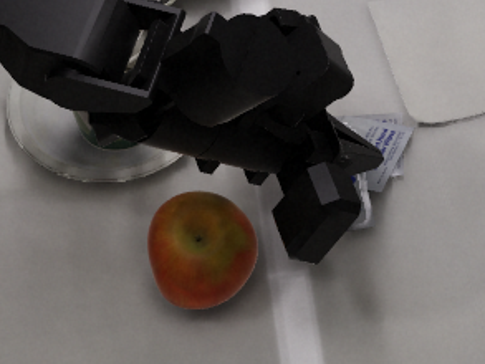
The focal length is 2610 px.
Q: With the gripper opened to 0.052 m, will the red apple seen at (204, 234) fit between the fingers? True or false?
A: False.
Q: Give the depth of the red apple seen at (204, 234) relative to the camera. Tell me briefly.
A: The red apple seen at (204, 234) has a depth from the camera of 1.77 m.
